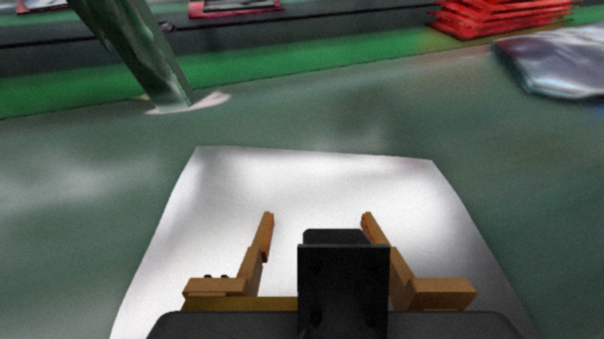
Question: What's the distance to pixel x=503, y=169 from the camera position? [cm]
Answer: 19.1cm

Question: How far away does pixel x=593, y=188 sit from the point where this was shot? [cm]
Answer: 17.7cm

Question: What's the spatial distance between pixel x=593, y=188 and pixel x=565, y=71? [cm]
Answer: 24.2cm

